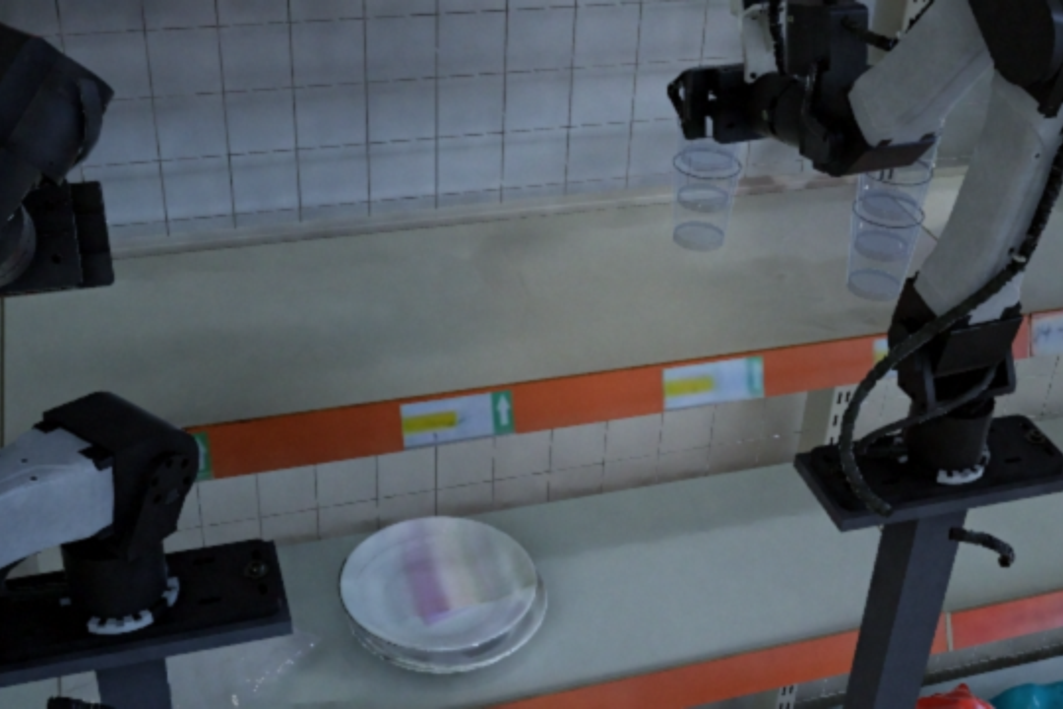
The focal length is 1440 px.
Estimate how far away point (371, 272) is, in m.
1.355
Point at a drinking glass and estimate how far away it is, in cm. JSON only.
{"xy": [867, 264], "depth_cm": 134.9}
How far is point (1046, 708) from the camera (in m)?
2.031
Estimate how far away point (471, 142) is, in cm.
146.6
